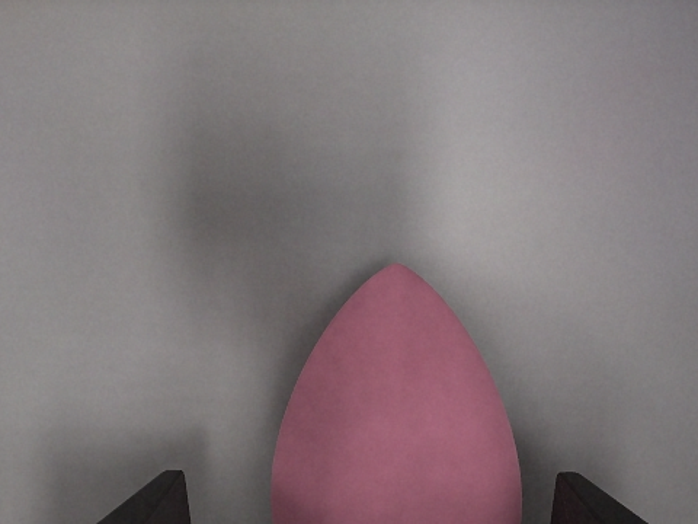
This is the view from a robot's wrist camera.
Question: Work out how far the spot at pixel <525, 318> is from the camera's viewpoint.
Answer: ~13.4 centimetres

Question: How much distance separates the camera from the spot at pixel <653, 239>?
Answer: ~13.2 centimetres

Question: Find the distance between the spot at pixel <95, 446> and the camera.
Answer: ~13.9 centimetres

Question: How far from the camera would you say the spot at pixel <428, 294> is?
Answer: ~11.6 centimetres

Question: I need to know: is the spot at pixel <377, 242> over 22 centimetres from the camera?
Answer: no

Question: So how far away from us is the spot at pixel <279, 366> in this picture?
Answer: ~13.6 centimetres

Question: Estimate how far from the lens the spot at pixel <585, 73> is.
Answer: ~12.9 centimetres

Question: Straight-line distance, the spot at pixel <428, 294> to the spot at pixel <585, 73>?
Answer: ~4.9 centimetres

